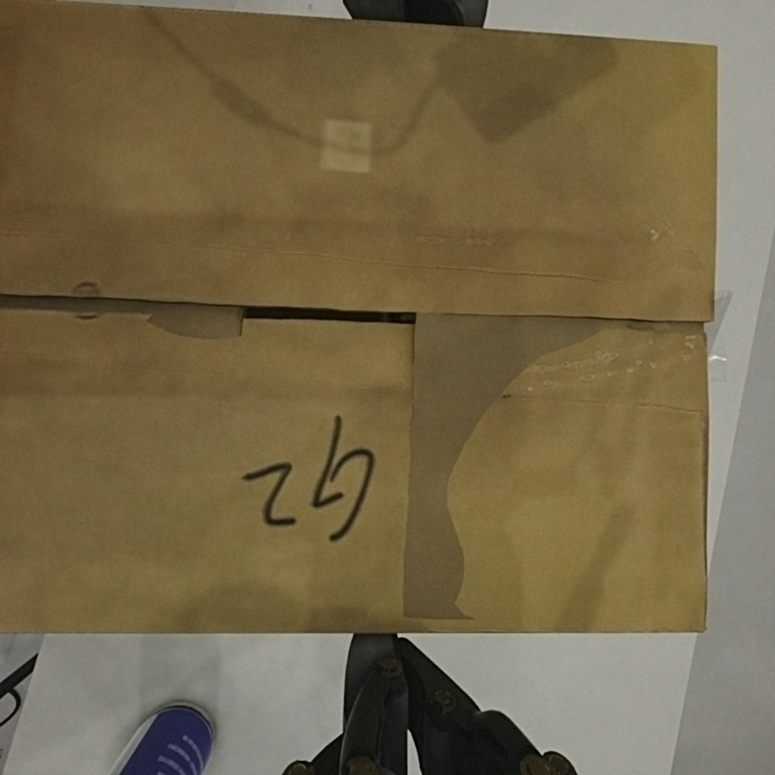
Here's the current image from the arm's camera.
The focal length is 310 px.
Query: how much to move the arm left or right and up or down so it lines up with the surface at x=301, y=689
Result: 8.4 cm to the left / 13.4 cm down
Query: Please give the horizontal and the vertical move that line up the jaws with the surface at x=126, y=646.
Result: 23.2 cm to the left / 8.8 cm down
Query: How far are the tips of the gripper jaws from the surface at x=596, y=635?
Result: about 27.7 cm
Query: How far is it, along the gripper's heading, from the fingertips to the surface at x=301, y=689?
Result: about 14.0 cm
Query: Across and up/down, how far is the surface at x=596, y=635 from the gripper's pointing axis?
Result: 20.0 cm to the right / 10.4 cm down
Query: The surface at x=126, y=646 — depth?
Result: about 26.5 cm
